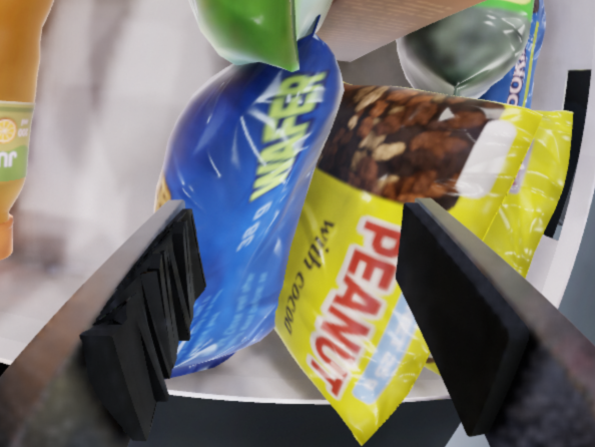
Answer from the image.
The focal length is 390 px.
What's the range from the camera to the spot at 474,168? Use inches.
4.0 inches
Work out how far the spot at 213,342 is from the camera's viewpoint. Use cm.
12.5 centimetres
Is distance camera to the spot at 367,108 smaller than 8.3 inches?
Yes
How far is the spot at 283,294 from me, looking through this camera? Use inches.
5.4 inches
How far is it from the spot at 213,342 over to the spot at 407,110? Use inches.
3.9 inches
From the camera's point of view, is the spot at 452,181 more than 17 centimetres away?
No
